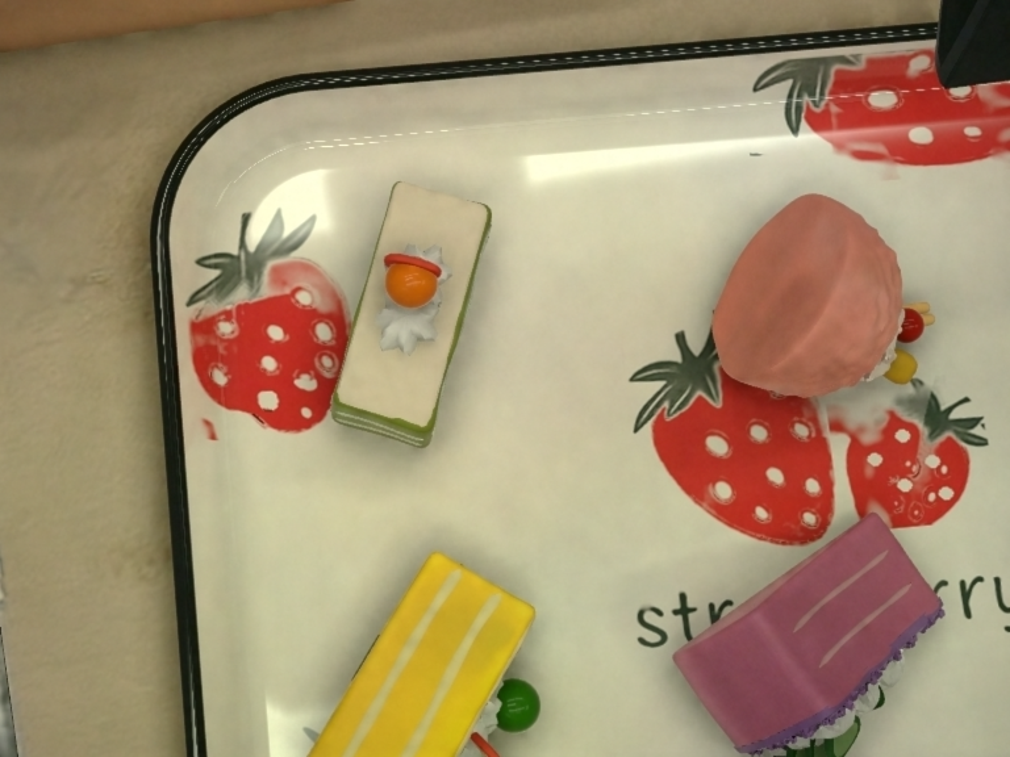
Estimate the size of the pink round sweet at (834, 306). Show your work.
True size ≈ 5.5 cm
Edges: (731, 269), (919, 338)
Size in the image = √((919 - 731)² + (338 - 269)²) = 200 px
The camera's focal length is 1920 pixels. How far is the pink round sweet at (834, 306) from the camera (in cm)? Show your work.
Depth = focal length · true size / size in the image = 1920 · 5.5 / 200 = 52.8 cm
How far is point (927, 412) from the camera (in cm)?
55.0
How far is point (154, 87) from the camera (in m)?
0.558
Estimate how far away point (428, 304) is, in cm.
51.1
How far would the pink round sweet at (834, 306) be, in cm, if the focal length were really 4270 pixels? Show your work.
Depth = focal length · true size / size in the image = 4270 · 5.5 / 200 = 117.4 cm
